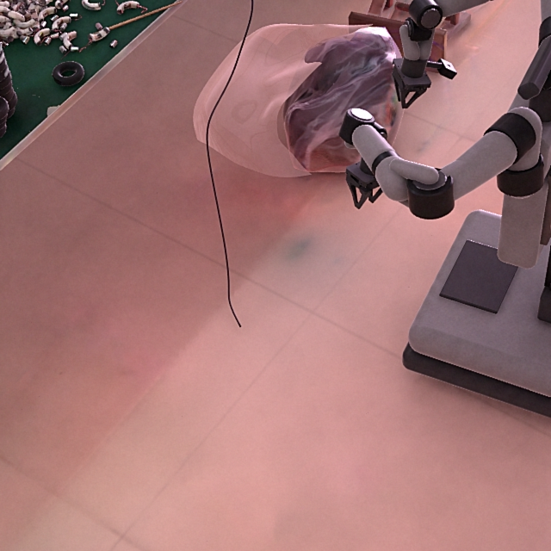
Distance of the spot at x=362, y=364 relative to the black ring @ x=67, y=67? No need to be exact.

They're about 1.1 metres apart.

In terms of distance to the camera, which is greater: the black ring @ x=67, y=67 or the spot at x=442, y=127?

The spot at x=442, y=127 is further away.

Order the spot at x=195, y=45 and the spot at x=362, y=364 by distance to the camera: which is closest?

That's the spot at x=362, y=364.

How far away does the spot at x=89, y=250 sit from the point where this was shot? No need to be exact.

Maybe 3.4 metres.

i need the depth for the spot at x=391, y=253
No need to be exact.

That's 3.3 metres.

How far away from the viewer does the spot at x=300, y=451 sit? No need to be exact.

About 2.9 metres from the camera.

So how far away from us is the spot at x=109, y=425 in this picture? No need to be exact.

It's roughly 3.0 metres from the lens.

